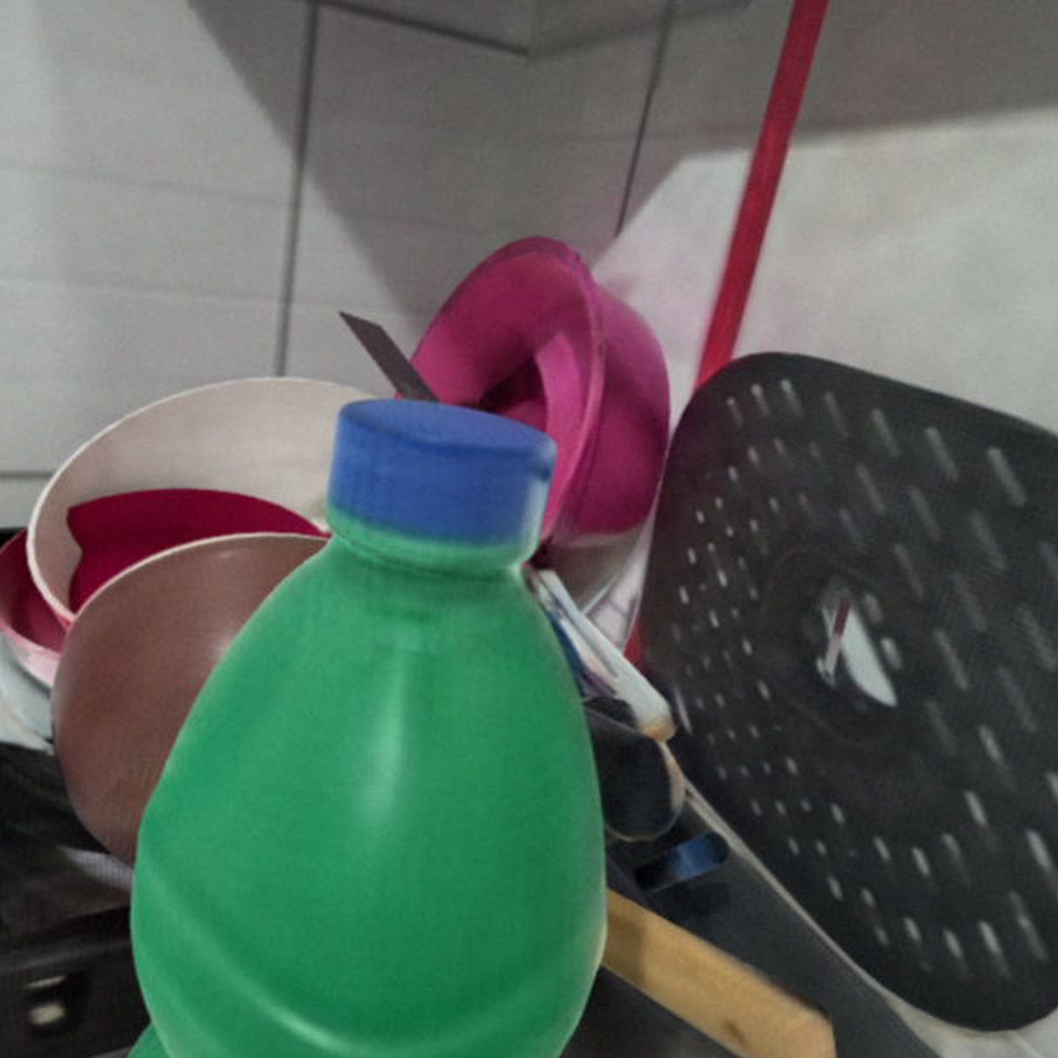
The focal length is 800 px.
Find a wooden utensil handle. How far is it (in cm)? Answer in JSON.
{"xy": [666, 956], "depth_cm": 18.5}
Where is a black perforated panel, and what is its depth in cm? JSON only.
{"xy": [999, 785], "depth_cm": 25.3}
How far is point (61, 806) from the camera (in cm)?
30.5
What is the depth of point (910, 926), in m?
0.280
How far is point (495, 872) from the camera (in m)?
0.105
